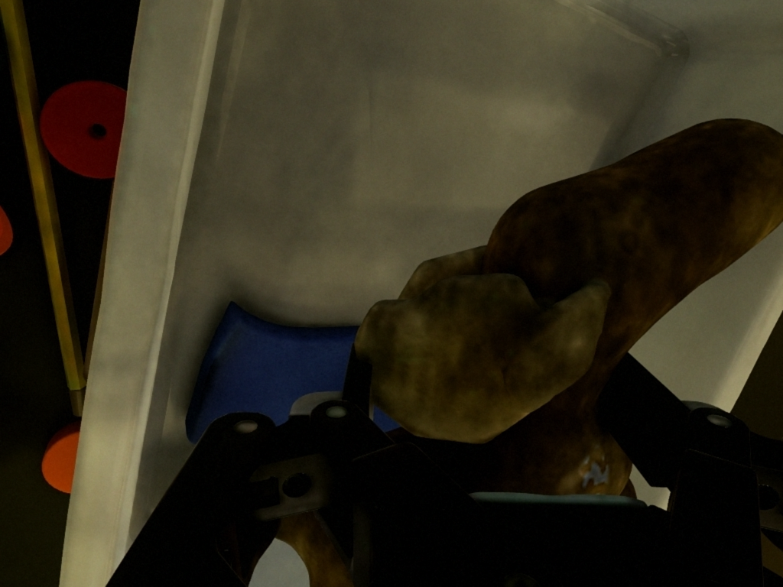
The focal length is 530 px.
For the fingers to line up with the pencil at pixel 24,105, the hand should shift 15.7 cm to the left.
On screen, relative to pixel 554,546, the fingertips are higher.
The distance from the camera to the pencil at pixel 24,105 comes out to 18.5 cm.
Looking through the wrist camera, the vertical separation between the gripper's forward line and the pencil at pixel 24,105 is 7.8 cm up.
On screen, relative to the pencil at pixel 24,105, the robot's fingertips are lower.
